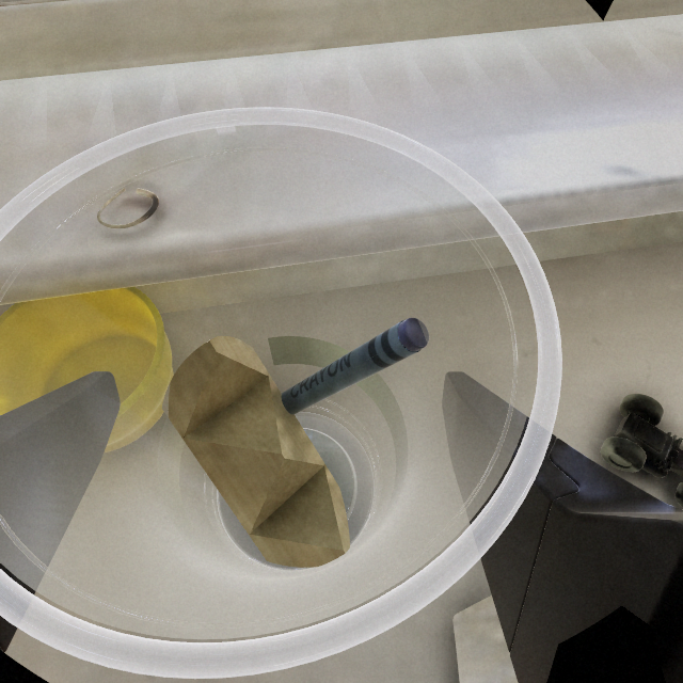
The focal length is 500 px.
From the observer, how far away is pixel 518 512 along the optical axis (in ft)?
0.264

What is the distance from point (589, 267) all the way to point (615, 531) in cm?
18.6

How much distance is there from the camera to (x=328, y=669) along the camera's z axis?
143 millimetres

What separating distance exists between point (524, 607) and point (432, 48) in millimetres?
174

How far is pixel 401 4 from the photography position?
0.550 feet

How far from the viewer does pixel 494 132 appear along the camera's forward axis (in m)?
0.151

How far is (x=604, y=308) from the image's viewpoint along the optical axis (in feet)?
0.674

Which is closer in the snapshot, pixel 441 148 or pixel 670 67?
pixel 441 148

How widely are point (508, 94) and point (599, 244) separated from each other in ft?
0.289

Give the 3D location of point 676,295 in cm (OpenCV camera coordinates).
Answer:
(14.1, -2.0, 20.9)

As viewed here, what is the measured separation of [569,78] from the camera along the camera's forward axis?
165 millimetres

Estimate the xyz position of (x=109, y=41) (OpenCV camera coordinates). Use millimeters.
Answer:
(-76, -98, 162)

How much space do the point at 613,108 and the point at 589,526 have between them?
5.79 inches

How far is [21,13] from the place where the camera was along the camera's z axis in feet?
0.497

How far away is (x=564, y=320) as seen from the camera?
0.665 feet

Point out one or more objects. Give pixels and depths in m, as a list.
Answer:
- blue crayon (408, 335): 0.108 m

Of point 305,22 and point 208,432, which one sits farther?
point 305,22

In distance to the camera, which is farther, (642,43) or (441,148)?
(642,43)
